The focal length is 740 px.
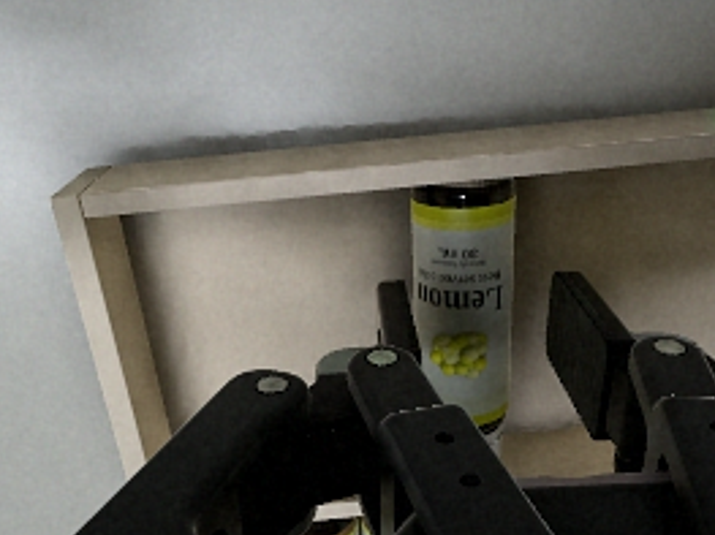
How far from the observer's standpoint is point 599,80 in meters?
0.178

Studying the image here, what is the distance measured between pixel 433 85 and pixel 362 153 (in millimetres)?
26

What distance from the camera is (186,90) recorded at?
0.175 m

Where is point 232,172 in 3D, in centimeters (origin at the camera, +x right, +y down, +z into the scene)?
(-2.7, -2.0, 16.1)

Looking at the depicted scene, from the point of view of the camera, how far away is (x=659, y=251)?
0.189 meters

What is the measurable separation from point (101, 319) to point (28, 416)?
0.060 m

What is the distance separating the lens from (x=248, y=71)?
0.174 m

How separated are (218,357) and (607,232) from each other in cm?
10.6

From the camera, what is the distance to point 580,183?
0.598 ft

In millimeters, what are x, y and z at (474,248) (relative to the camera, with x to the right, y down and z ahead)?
(26, -4, 162)

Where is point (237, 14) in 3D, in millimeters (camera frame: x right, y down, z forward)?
(-27, -56, 170)

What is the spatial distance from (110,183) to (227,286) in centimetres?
4.0

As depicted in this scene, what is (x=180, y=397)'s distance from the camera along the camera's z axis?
19.9 cm

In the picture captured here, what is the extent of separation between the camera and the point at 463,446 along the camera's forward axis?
0.301 ft

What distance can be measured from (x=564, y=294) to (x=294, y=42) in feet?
0.272

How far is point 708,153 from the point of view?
157 mm

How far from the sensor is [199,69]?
0.173 meters
